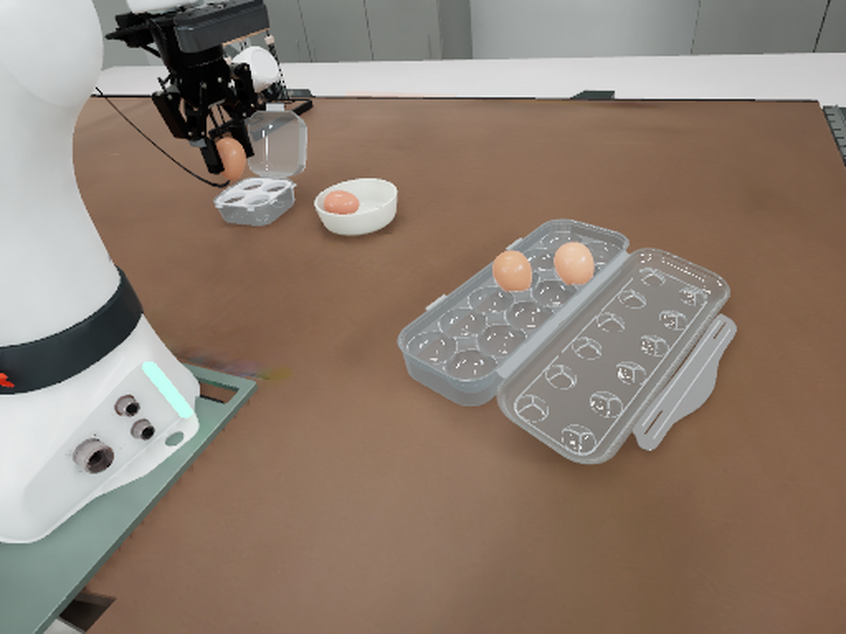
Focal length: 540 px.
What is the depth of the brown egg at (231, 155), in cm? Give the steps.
Actual size ≈ 5.6 cm
Opposite edges: (228, 137), (236, 179)
Apparent size = sqrt((236 - 228)^2 + (179 - 137)^2) = 43 px
Distance from the camera = focal length * actual size / apparent size = 540 * 5.6 / 43 = 70.3 cm
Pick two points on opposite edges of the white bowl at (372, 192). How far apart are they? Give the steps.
Actual size ≈ 10.9 cm
Opposite edges: (318, 213), (396, 200)
Apparent size = sqrt((396 - 318)^2 + (213 - 200)^2) = 79 px
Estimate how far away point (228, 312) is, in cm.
64.5
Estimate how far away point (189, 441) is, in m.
0.477
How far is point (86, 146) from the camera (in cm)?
125.5
